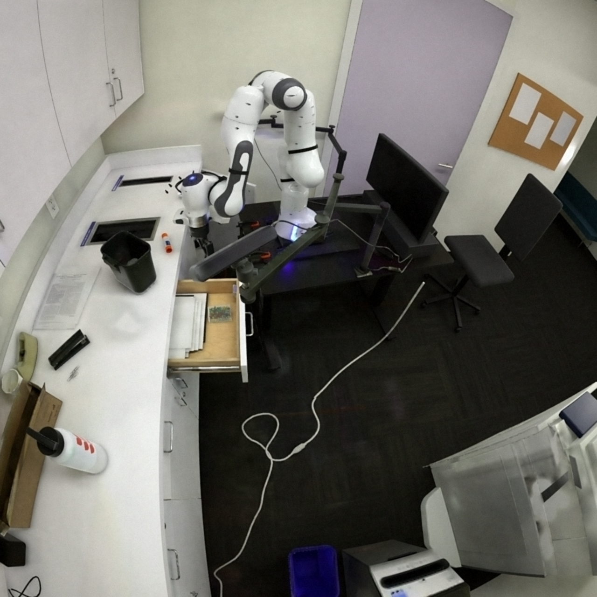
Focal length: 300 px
If I'm looking through this camera, how far away is the white water bottle @ 74,447? Tell me briefly. -> I'd say 51 centimeters.
Which one is more in the foreground, the office chair @ 489,270 or the black landfill bin @ 123,244? Tell me briefly. -> The black landfill bin sits closer.
Hey, which is nearer the camera, the surface at 340,341 or the surface at 92,190? Tell me briefly. -> Going with the surface at 92,190.
Compared to the surface at 118,308, how much farther from the lens is the surface at 317,318? Tell me briefly. -> The gap is 113 centimeters.
distance from camera to the surface at 211,326? Tell me briefly. -> Depth: 114 centimeters.
Range to the surface at 352,543? Tell me briefly. -> That's 123 centimeters.
